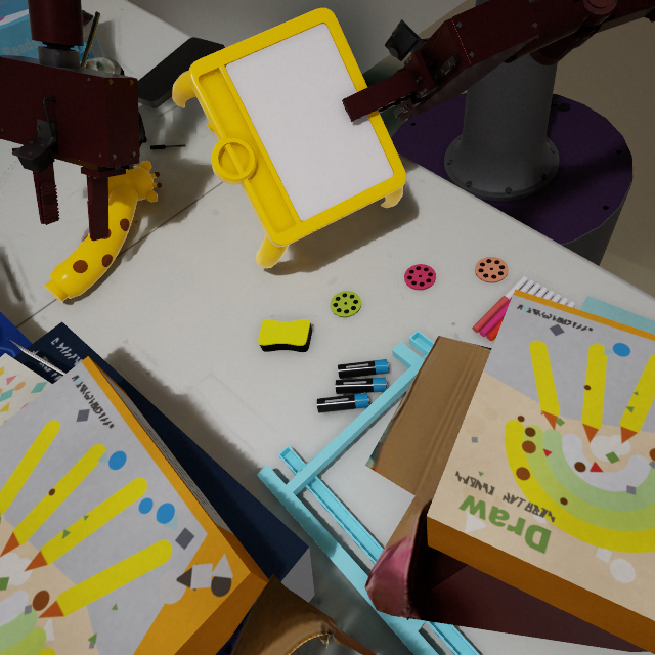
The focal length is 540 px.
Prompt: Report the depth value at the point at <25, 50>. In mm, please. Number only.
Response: 731

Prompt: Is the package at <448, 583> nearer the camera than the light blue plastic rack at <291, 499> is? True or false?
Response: true

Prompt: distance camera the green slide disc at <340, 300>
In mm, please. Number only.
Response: 587

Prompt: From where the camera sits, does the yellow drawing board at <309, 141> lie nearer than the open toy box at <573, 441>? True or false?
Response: false

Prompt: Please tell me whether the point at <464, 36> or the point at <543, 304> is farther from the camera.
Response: point at <464, 36>

